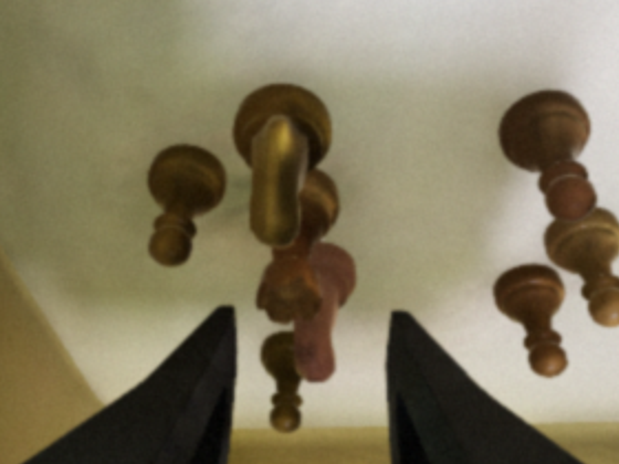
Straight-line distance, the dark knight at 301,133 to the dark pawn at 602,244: 5.6 centimetres.
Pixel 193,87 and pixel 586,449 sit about 12.9 centimetres from each other.
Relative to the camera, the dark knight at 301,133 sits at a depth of 9.1 centimetres.
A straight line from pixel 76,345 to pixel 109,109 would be 6.8 centimetres long.
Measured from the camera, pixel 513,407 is 15.7 centimetres away.
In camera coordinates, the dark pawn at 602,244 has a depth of 10.7 centimetres.
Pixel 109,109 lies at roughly 9.9 centimetres from the camera.
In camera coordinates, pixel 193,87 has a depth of 9.5 centimetres.
